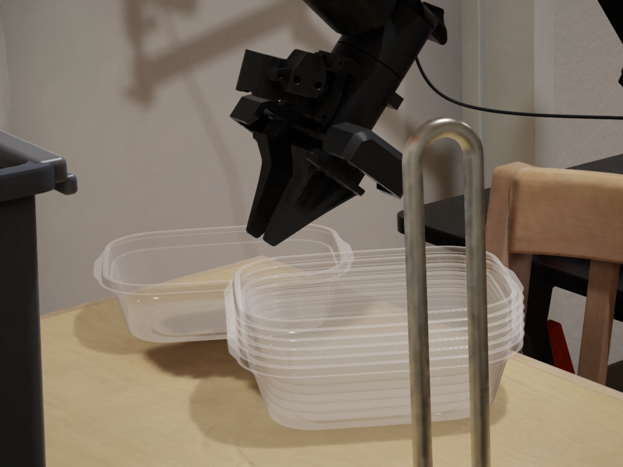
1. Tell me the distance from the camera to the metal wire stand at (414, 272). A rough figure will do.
0.8 m
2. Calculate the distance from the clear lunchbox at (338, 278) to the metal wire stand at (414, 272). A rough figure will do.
0.5 m
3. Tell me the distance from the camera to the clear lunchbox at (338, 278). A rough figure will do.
1.3 m
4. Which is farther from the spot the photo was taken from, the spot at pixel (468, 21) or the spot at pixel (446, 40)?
the spot at pixel (468, 21)
